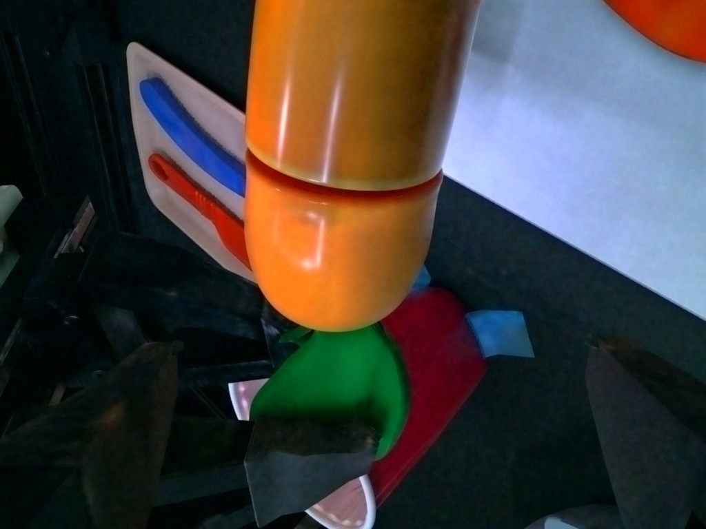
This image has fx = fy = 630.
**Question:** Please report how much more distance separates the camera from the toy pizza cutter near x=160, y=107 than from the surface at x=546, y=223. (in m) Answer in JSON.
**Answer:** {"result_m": 0.182}

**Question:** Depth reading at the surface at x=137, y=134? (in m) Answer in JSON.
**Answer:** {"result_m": 0.503}

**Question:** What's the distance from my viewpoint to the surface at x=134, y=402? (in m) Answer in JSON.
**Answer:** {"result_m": 0.080}

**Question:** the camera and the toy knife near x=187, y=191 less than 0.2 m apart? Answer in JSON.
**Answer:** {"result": false}

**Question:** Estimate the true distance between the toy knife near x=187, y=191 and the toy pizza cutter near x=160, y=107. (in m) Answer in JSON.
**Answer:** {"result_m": 0.068}

